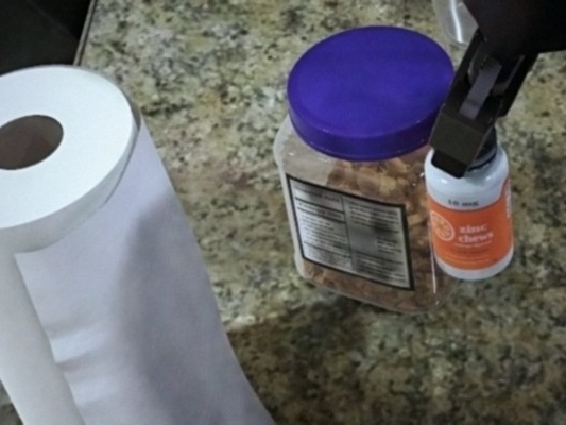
At what distance from the camera does the point at x=133, y=341 appear?
Answer:
84.2 cm
At what distance from the camera does the point at x=442, y=404 appear?
Answer:
101.0 cm
At what distance from the camera does the point at x=447, y=398 appear?
Answer:
101.2 cm
At what distance from the camera does the point at x=544, y=124 appear?
Answer:
118.5 cm
At what distance from the camera does the point at x=377, y=393 appear?
Answer:
102.3 cm
At what distance from the camera does the point at x=323, y=298 appear?
Answer:
109.1 cm
need distance the point at x=186, y=111 to the point at x=544, y=124
Answer:
30.1 cm
is the camera less than 300 cm away from the point at x=186, y=111
True or false?
Answer:
true
